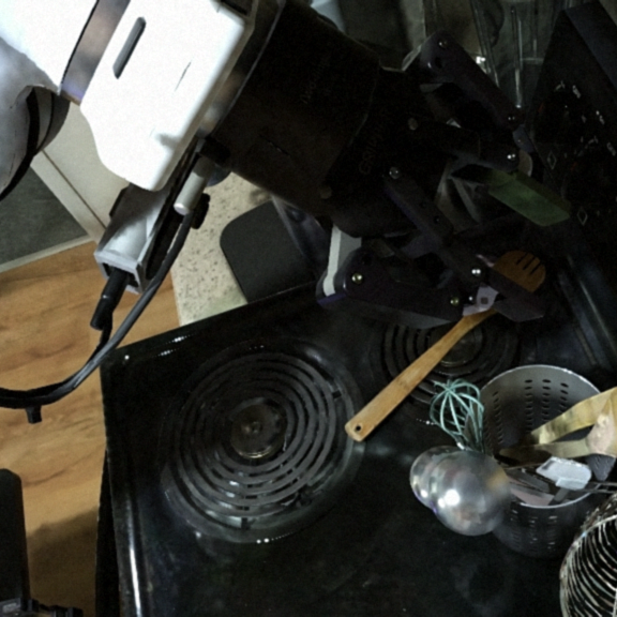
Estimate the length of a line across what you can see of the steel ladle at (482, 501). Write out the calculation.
Real size ≈ 5.7 cm
Edge pixels: (463, 534), (502, 468)
Size in pixels = √((502 - 463)² + (534 - 468)²) = 77 px
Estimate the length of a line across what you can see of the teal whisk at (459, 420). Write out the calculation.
Real size ≈ 3.6 cm
Edge pixels: (438, 425), (482, 416)
Size in pixels = √((482 - 438)² + (425 - 416)²) = 45 px
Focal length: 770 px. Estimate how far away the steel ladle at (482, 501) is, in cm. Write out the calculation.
Distance from the camera = focal length · real size / size in pixels = 770 · 5.7 / 77 = 57.0 cm
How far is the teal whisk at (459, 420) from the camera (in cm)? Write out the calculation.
Distance from the camera = focal length · real size / size in pixels = 770 · 3.6 / 45 = 61.6 cm
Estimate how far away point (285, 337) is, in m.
0.920
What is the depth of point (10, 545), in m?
1.002
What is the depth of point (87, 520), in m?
1.839
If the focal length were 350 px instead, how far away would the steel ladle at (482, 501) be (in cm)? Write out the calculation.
Distance from the camera = focal length · real size / size in pixels = 350 · 5.7 / 77 = 25.9 cm
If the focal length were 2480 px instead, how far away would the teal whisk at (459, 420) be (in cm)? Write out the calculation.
Distance from the camera = focal length · real size / size in pixels = 2480 · 3.6 / 45 = 198.4 cm
